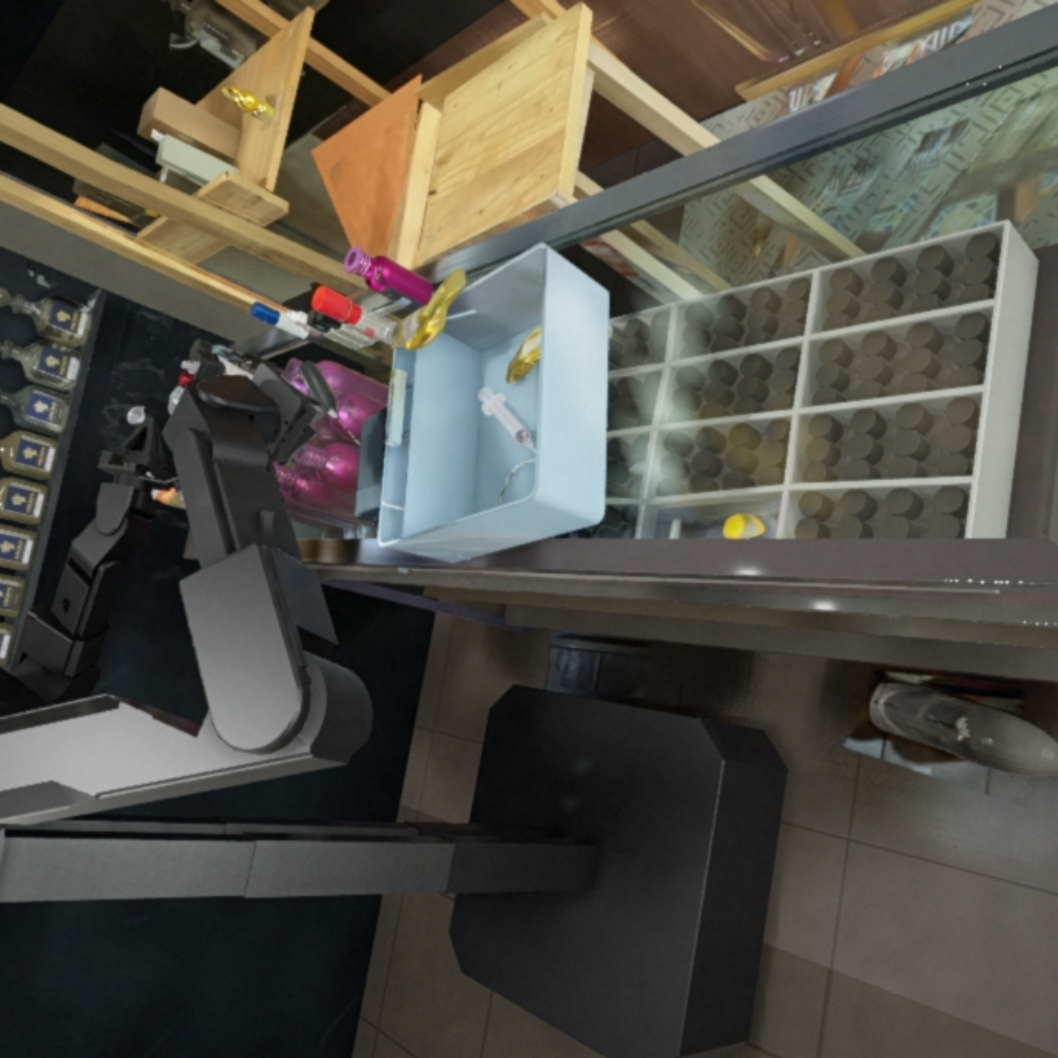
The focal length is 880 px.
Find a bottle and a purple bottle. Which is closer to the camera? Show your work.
Bottle: at (970, 724), depth ~ 133.8 cm
Purple bottle: at (418, 292), depth ~ 117.8 cm
Depths: 117.8 < 133.8
Closer to the camera: purple bottle
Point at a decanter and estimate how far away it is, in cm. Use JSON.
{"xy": [25, 498], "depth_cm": 170.7}
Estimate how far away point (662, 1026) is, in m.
1.450
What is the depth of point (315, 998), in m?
2.312
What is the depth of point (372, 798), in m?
2.406
